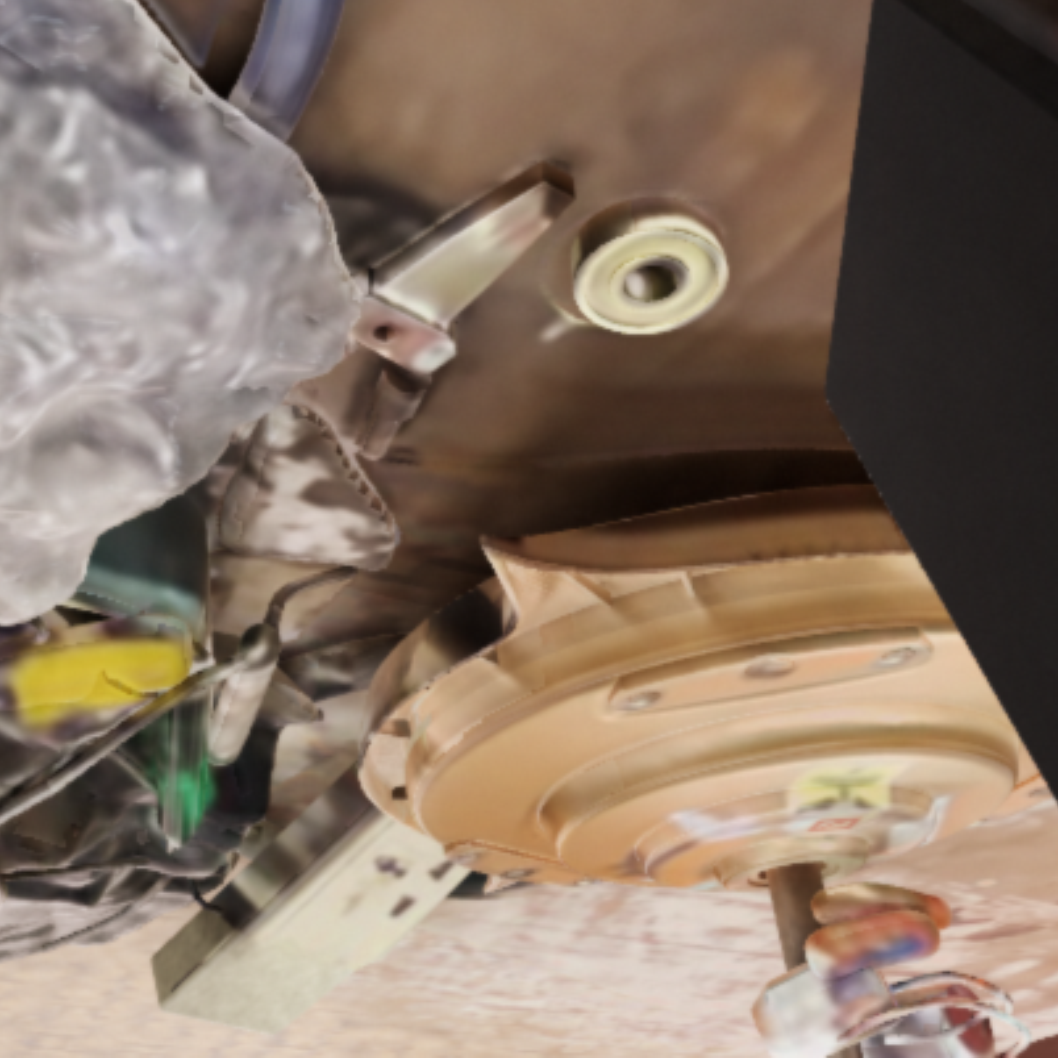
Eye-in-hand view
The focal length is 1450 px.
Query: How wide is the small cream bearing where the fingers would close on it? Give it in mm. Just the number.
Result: 32
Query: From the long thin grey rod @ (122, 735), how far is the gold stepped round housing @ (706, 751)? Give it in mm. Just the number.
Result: 146
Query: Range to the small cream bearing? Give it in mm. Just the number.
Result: 301
